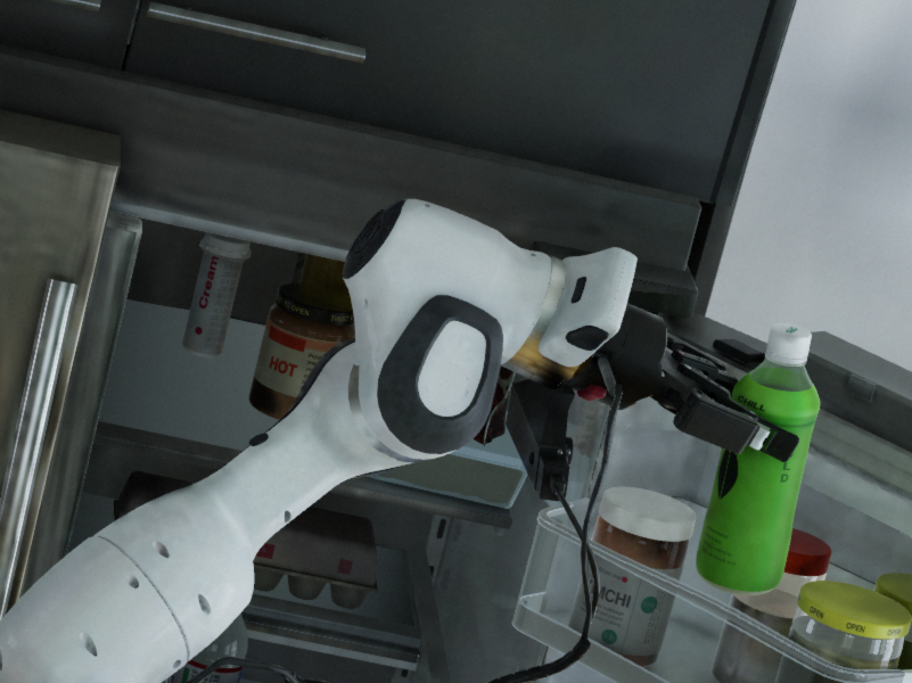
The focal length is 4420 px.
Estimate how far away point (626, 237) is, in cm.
355.1
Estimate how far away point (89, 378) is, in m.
3.522
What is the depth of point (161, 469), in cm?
422.8
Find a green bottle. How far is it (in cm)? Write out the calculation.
Location: (757, 495)
Endpoints: (733, 592), (783, 363)
Span in the image = √((783 − 733)² + (592 − 363)²) = 234 px
Real span ≈ 17.7 cm
Distance from the camera = focal length × real span ÷ span in the image = 4420 × 17.7 ÷ 234 = 334.3 cm
